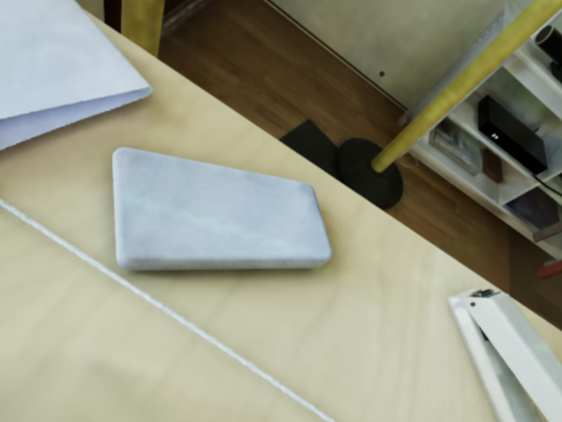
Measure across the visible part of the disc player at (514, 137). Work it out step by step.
Physical size: about 39.0 cm
Endpoints: (478, 108), (548, 165)
Size in the image = sqrt((548 - 478)^2 + (165 - 108)^2) = 90 px
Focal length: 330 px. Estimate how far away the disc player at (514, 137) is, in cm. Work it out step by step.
Distance from the camera = focal length * physical size / size in the image = 330 * 39.0 / 90 = 143.0 cm
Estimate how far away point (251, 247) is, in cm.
16.8
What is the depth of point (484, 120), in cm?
134.6
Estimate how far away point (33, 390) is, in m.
0.121
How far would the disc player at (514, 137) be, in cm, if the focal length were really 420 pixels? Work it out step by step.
Distance from the camera = focal length * physical size / size in the image = 420 * 39.0 / 90 = 182.0 cm
